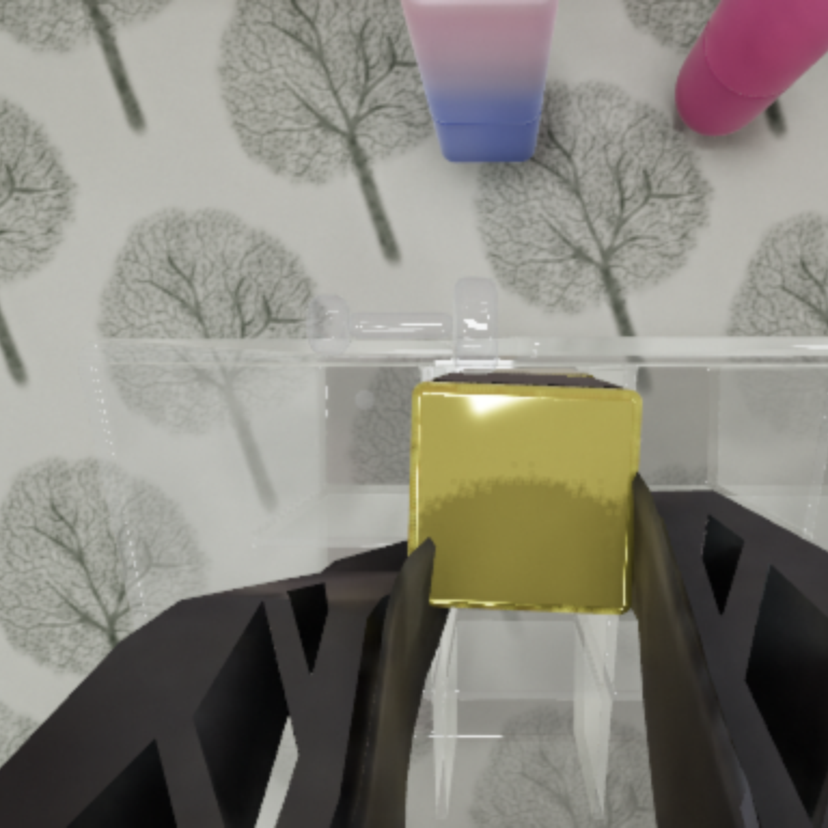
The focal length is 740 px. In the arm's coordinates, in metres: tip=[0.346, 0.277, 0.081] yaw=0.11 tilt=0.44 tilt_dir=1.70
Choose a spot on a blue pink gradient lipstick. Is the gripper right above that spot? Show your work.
Blue pink gradient lipstick: at (518, 149)
Spot straight below the gripper: (512, 455)
Offset right in the image ~ 0.001 m
Offset up in the image ~ 0.057 m
Image right, in the arm's axes = (cos(yaw), sin(yaw)) = (cos(0.11), sin(0.11)) = (0.994, 0.110)
Image up, in the arm's axes = (-sin(yaw), cos(yaw)) = (-0.110, 0.994)
Move = offset right * image right + offset up * image up = 0.001 * (0.994, 0.110) + 0.057 * (-0.110, 0.994) = (-0.005, 0.057) m
New position = tip + move = (0.346, 0.277) + (-0.005, 0.057) = (0.341, 0.334) m
Length of the move = sqrt((-0.005)**2 + 0.057**2) = 0.057 m
Lined up (within 0.02 m)? 0.057 >= 0.02, so no
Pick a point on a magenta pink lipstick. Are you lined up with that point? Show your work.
Magenta pink lipstick: at (704, 98)
Spot straight below the gripper: (512, 455)
Offset right in the image ~ 0.036 m
Offset up in the image ~ 0.063 m
Image right, in the arm's axes = (cos(yaw), sin(yaw)) = (cos(0.11), sin(0.11)) = (0.994, 0.110)
Image up, in the arm's axes = (-sin(yaw), cos(yaw)) = (-0.110, 0.994)
Move = offset right * image right + offset up * image up = 0.036 * (0.994, 0.110) + 0.063 * (-0.110, 0.994) = (0.029, 0.067) m
New position = tip + move = (0.346, 0.277) + (0.029, 0.067) = (0.375, 0.344) m
Length of the move = sqrt(0.029**2 + 0.067**2) = 0.073 m
Lined up (within 0.02 m)? 0.073 >= 0.02, so no
